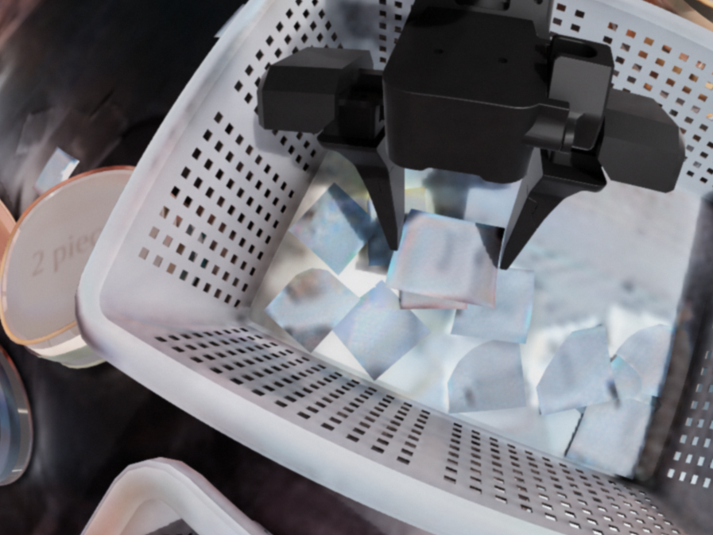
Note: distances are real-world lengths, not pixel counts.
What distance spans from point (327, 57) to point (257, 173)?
0.117 metres

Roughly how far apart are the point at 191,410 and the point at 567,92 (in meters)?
0.192

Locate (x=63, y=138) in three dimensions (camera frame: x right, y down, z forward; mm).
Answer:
(-303, -133, 424)

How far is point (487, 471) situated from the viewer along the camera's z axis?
214 mm

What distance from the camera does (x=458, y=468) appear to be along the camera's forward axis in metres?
0.206

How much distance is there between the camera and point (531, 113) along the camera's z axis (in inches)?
4.80

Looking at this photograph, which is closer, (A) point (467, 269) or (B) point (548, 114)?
(B) point (548, 114)

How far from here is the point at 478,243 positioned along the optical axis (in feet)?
0.855

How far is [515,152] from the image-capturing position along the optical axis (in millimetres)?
134

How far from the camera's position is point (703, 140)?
0.266 m

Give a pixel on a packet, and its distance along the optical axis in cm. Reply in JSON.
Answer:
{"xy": [581, 357], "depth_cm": 28.7}

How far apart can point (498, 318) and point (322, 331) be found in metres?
0.117

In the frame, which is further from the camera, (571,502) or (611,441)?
(611,441)

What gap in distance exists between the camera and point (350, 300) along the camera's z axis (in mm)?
323

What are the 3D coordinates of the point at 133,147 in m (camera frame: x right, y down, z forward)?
(-0.204, -0.110, 0.401)

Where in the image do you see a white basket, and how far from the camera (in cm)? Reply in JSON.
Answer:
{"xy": [600, 269], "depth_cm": 30.3}

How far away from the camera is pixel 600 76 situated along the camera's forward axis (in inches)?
4.63

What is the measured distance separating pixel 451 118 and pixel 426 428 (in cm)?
18.1

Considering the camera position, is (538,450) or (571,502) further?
(538,450)
